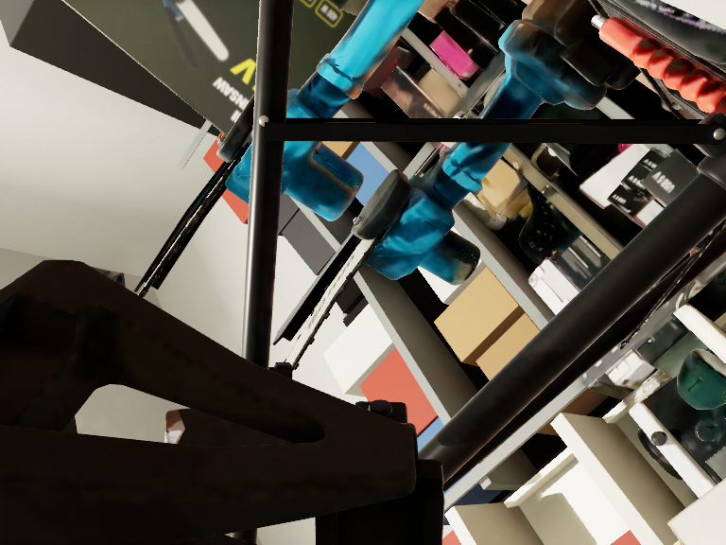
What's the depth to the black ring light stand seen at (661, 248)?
Approximately 29.1 cm.

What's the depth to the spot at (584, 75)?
Approximately 45.3 cm.

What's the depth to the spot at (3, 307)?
Approximately 10.7 cm.

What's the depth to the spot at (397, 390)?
Approximately 196.6 cm.

